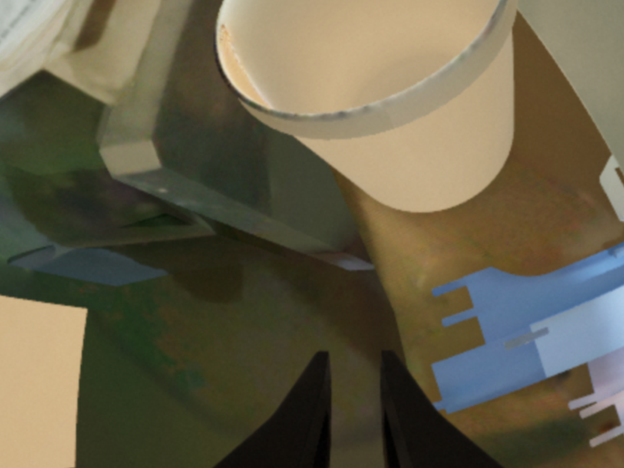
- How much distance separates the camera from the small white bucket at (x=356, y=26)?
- 8.8in
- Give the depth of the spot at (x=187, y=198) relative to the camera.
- 16.6in
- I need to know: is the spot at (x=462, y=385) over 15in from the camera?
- no
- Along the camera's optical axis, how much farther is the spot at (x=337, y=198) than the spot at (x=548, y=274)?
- 17.1in
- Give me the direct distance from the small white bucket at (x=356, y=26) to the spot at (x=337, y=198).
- 16.2in
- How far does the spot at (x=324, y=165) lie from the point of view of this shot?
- 22.7in
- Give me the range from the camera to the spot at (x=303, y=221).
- 21.6in
